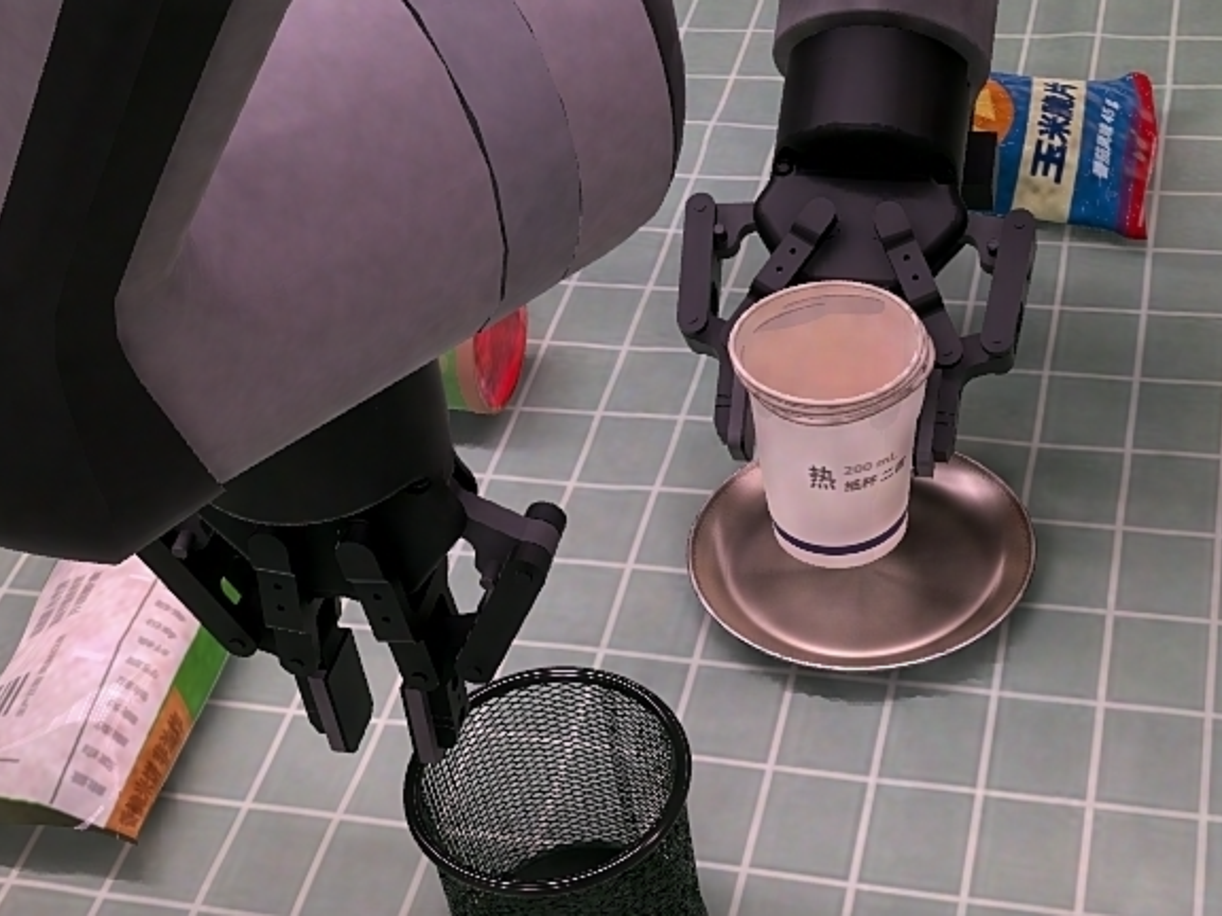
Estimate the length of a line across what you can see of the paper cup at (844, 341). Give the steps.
Real size ≈ 7.2 cm
Edge pixels: (730, 356), (922, 332)
Size in the image = √((922 - 730)² + (356 - 332)²) = 193 px
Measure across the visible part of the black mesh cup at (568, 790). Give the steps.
Real size ≈ 9.1 cm
Edge pixels: (403, 790), (689, 790)
Size in the image = 689 - 403 = 286 px
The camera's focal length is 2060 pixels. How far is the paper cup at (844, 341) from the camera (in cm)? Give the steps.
Distance from the camera = focal length × real size / size in the image = 2060 × 7.2 / 193 = 76.8 cm
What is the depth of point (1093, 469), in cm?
86.3
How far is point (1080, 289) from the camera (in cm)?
95.3
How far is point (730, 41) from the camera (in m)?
1.159
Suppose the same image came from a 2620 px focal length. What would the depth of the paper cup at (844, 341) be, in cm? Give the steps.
Distance from the camera = focal length × real size / size in the image = 2620 × 7.2 / 193 = 97.7 cm
